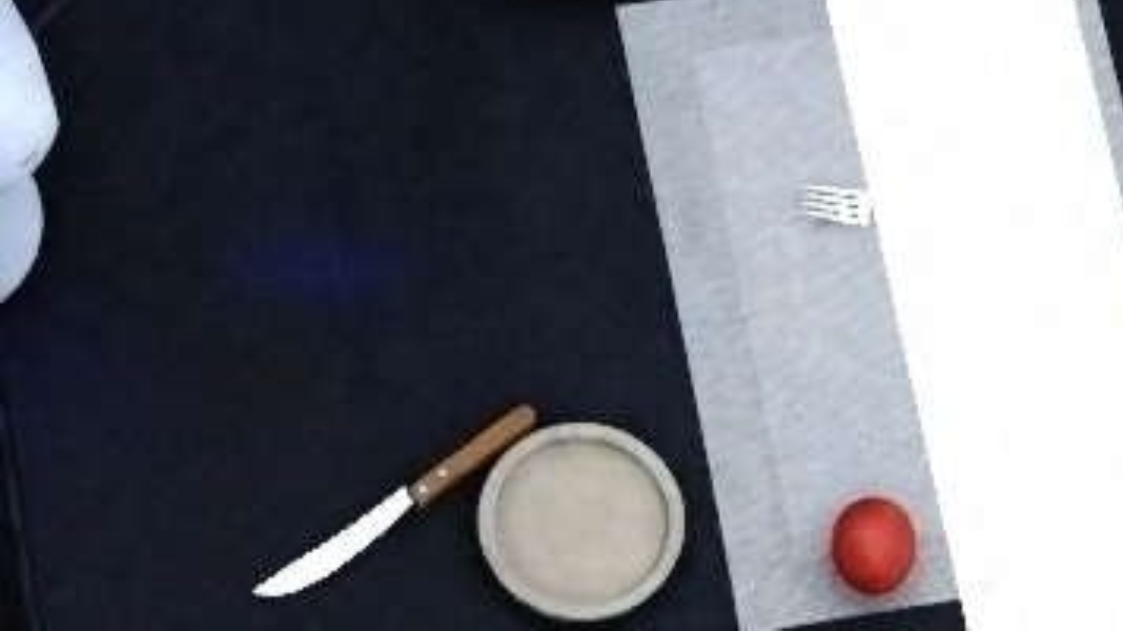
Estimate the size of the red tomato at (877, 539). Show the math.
Actual span ≈ 5.6 cm
Edges: (840, 577), (905, 512)
Apparent span = √((905 − 840)² + (577 − 512)²) = 92 px
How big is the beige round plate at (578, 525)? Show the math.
Actual span ≈ 12.8 cm
Edges: (508, 449), (650, 592)
Apparent span = √((650 − 508)² + (592 − 449)²) = 202 px
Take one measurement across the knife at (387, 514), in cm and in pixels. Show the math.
Actual span ≈ 20.1 cm
Edges: (270, 596), (534, 413)
Apparent span = √((534 − 270)² + (596 − 413)²) = 321 px
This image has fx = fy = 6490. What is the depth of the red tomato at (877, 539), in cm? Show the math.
Distance = focal length × actual span / apparent span = 6490 × 5.6 / 92 = 395.0 cm
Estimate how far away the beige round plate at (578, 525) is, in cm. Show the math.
Distance = focal length × actual span / apparent span = 6490 × 12.8 / 202 = 411.2 cm
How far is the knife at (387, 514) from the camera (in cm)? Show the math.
Distance = focal length × actual span / apparent span = 6490 × 20.1 / 321 = 406.4 cm
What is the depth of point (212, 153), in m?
4.138
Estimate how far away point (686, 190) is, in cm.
416.2
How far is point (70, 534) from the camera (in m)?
4.017
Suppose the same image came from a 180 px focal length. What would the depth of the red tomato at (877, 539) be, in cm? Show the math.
Distance = focal length × actual span / apparent span = 180 × 5.6 / 92 = 11.0 cm
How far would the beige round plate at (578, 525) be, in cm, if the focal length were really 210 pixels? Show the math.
Distance = focal length × actual span / apparent span = 210 × 12.8 / 202 = 13.3 cm
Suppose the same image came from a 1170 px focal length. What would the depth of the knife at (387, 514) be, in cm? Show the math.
Distance = focal length × actual span / apparent span = 1170 × 20.1 / 321 = 73.3 cm
